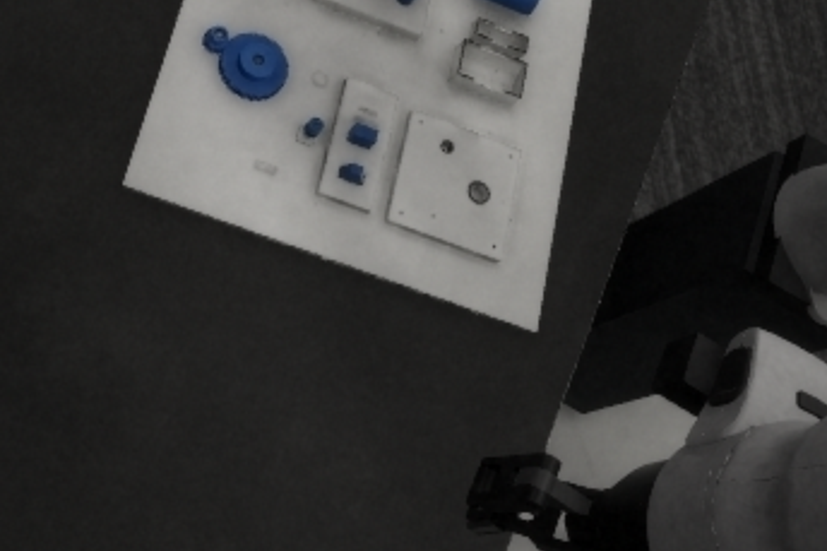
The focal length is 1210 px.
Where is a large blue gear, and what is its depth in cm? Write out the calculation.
Pixel: (251, 83)
Edges: (228, 41), (278, 91)
Apparent size = sqrt((278 - 228)^2 + (91 - 41)^2) = 71 px
Real size: about 6.2 cm
Depth = focal length * real size / apparent size = 1210 * 6.2 / 71 = 105.7 cm
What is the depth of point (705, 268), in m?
1.223
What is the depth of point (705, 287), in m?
1.213
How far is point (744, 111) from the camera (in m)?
2.176
